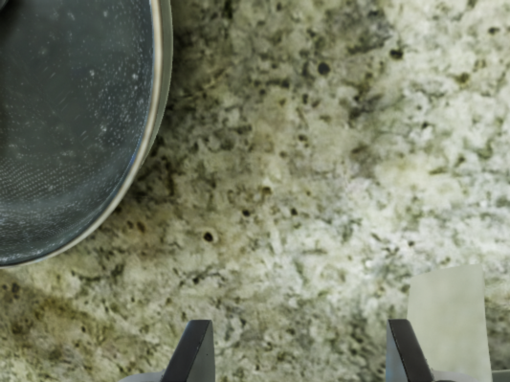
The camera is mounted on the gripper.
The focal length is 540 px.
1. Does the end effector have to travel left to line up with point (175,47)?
Yes.
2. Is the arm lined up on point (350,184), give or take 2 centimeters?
No.
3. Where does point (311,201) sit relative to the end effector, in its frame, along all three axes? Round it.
Right: 0 centimeters, up: 1 centimeter, forward: 14 centimeters.
